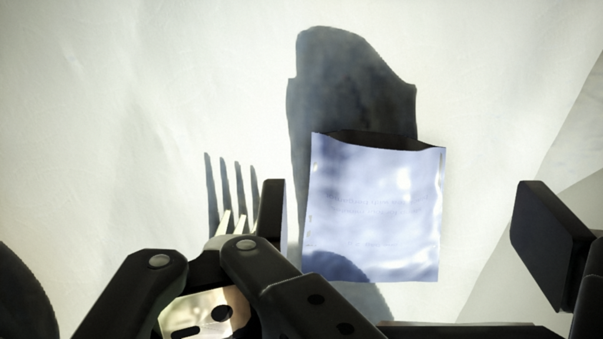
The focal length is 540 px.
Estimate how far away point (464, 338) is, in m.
0.10
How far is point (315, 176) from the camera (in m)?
0.20
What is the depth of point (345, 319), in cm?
9.0
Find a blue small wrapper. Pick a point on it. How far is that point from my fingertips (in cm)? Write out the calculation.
Where the fingertips would meet: at (394, 197), depth ≈ 17.3 cm
Blue small wrapper: at (368, 230), depth ≈ 20.9 cm
Ahead = object depth − fingertip depth = 20.9 − 17.3 = 3.6 cm
Right of the fingertips ≈ -0.4 cm
Down from the fingertips ≈ 1.5 cm
Straight-line distance = √(ahead² + right² + down²) = √(3.6² + (-0.4)² + 1.5²) = 3.9 cm
